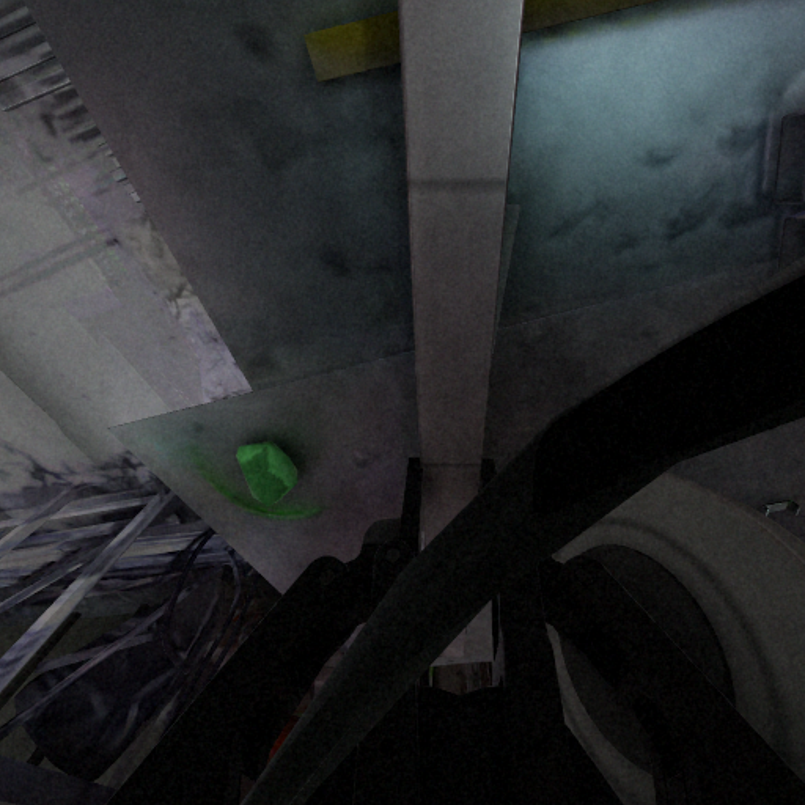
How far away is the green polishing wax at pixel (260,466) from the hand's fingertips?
96 mm

